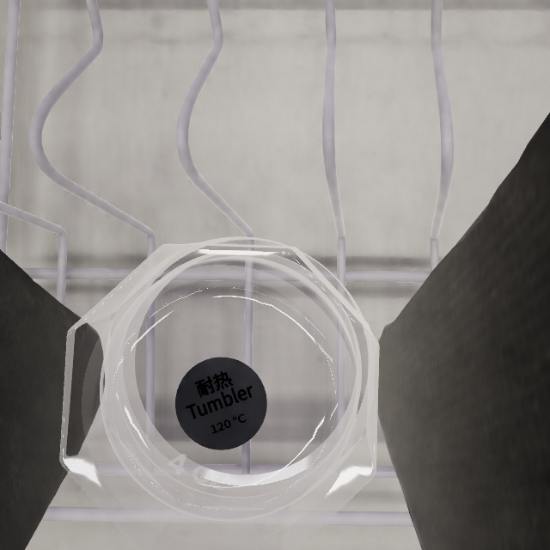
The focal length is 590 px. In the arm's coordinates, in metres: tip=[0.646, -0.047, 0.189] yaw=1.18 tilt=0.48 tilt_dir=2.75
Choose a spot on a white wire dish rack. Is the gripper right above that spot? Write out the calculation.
White wire dish rack: pixel (331, 30)
Going straight down, the gripper lands at: (250, 333)
Offset right in the image ≈ 0.022 m
Offset up in the image ≈ 0.076 m
Image right, in the arm's axes = (cos(yaw), sin(yaw)) = (cos(1.18), sin(1.18)) = (0.381, 0.925)
Image up, in the arm's axes = (-sin(yaw), cos(yaw)) = (-0.925, 0.381)
Move = offset right * image right + offset up * image up = 0.022 * (0.381, 0.925) + 0.076 * (-0.925, 0.381) = (-0.062, 0.049) m
Goal = tip + move = (0.646, -0.047) + (-0.062, 0.049) = (0.584, 0.002) m
Length of the move = sqrt((-0.062)^2 + 0.049^2) = 0.079 m
Lined up (within 0.02 m)? 0.079 >= 0.02, so no
